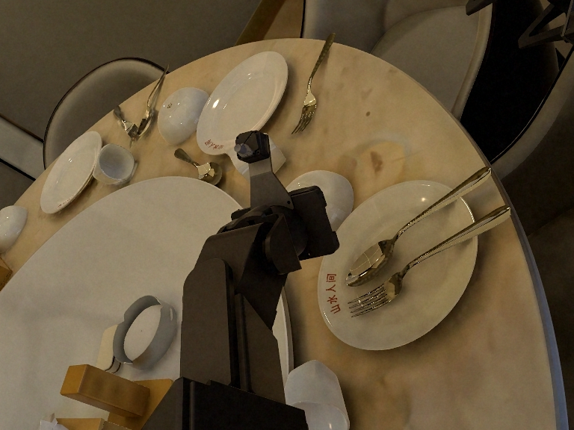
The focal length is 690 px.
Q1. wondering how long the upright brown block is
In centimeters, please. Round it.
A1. Around 11 cm

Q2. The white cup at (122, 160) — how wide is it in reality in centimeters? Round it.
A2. Around 7 cm

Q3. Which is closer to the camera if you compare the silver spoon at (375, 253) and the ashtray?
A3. The silver spoon

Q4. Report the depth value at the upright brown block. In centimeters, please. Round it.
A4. Around 88 cm

